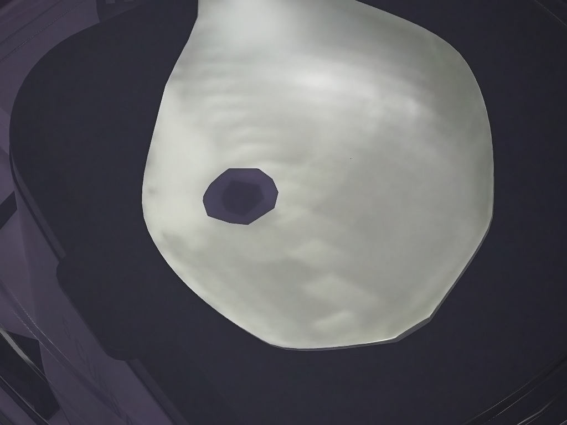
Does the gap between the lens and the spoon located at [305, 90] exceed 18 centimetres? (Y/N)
Y
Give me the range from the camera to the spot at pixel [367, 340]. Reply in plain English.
In this image, the depth of the spot at pixel [367, 340] is roughly 40.1 centimetres.
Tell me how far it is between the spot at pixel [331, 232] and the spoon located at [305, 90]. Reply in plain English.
The distance of the spot at pixel [331, 232] from the spoon located at [305, 90] is about 3.5 centimetres.
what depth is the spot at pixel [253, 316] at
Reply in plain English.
Seen from the camera, the spot at pixel [253, 316] lies at a depth of 41.3 centimetres.
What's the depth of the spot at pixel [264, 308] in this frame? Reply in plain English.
The image puts the spot at pixel [264, 308] at a depth of 41.6 centimetres.
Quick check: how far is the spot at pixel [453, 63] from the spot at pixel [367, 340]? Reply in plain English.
The spot at pixel [453, 63] and the spot at pixel [367, 340] sit about 6.3 centimetres from each other.
